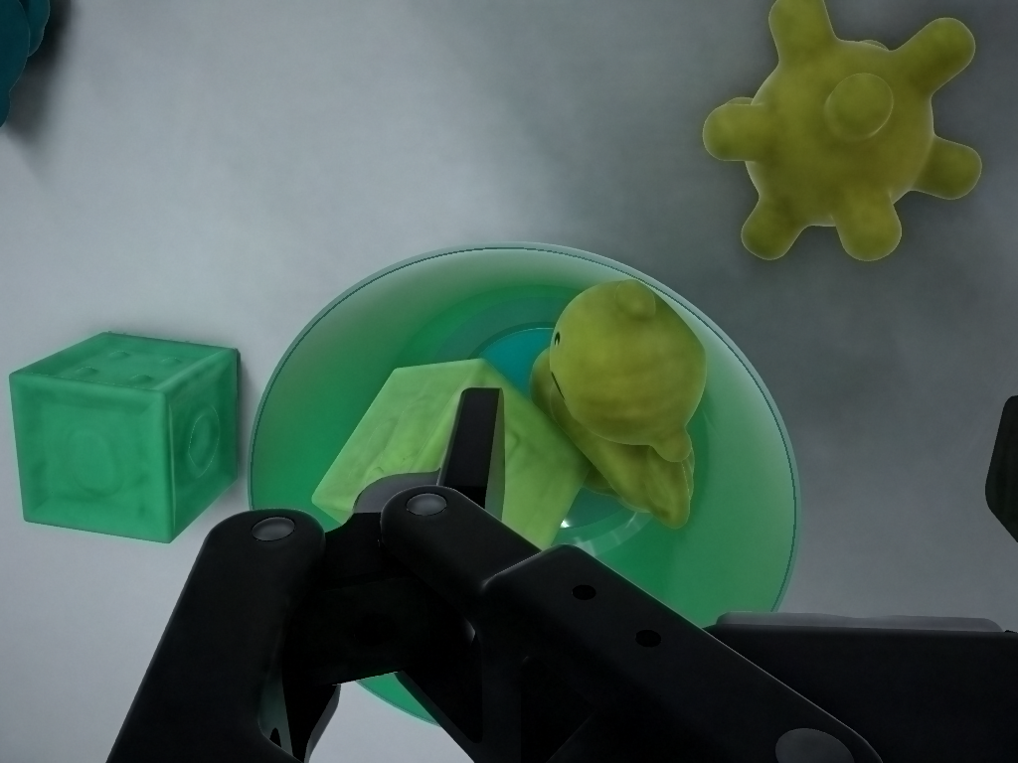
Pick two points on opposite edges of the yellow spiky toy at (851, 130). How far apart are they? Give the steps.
True size ≈ 6.0 cm
Edges: (703, 129), (934, 131)
Size in the image = sqrt((934 - 703)^2 + (131 - 129)^2) = 231 px
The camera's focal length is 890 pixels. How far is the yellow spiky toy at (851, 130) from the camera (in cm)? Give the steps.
Distance from the camera = focal length * true size / size in the image = 890 * 6.0 / 231 = 23.1 cm
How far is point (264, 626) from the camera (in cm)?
9.3
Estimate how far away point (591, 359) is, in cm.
23.4
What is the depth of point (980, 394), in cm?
29.7
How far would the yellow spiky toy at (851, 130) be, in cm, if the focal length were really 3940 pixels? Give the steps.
Distance from the camera = focal length * true size / size in the image = 3940 * 6.0 / 231 = 102.3 cm
